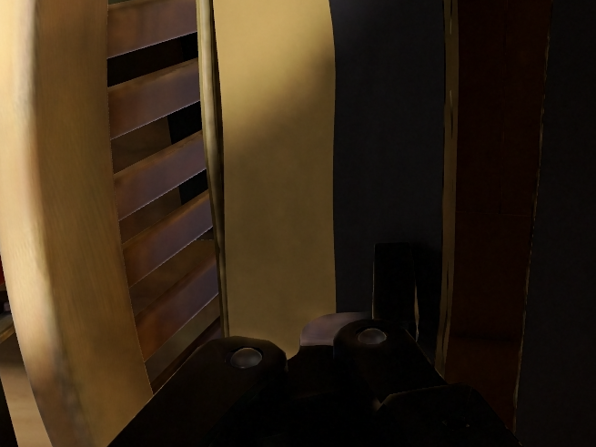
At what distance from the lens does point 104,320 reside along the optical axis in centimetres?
46.5

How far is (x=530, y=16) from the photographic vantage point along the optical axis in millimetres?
421

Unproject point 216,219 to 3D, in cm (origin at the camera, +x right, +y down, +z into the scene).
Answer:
(-2.3, -0.1, 23.3)

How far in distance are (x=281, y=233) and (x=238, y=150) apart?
0.084ft

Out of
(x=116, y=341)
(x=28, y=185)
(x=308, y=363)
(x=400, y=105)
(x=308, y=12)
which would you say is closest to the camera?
(x=308, y=363)

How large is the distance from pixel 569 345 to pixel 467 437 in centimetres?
13.8

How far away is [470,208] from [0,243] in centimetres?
24.7

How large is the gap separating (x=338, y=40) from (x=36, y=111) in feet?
0.851

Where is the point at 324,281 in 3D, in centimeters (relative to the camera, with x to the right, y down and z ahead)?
(0.6, 1.4, 19.5)

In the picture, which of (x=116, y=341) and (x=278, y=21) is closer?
(x=278, y=21)

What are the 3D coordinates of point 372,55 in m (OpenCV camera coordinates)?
(0.015, -0.032, 0.162)

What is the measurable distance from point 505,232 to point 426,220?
313 mm

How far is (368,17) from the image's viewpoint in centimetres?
16.0

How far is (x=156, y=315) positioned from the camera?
0.520 m

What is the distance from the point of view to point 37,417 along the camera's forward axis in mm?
1598

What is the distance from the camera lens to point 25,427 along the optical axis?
5.292ft

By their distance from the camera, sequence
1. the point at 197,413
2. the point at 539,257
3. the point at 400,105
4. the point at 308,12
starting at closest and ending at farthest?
the point at 197,413 < the point at 400,105 < the point at 308,12 < the point at 539,257

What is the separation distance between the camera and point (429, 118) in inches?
6.02

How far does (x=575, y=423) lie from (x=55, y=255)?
28.2cm

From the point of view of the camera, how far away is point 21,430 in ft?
5.306

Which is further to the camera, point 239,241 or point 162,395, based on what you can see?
point 239,241

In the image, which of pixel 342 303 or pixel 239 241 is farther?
pixel 239 241

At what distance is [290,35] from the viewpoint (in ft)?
0.615
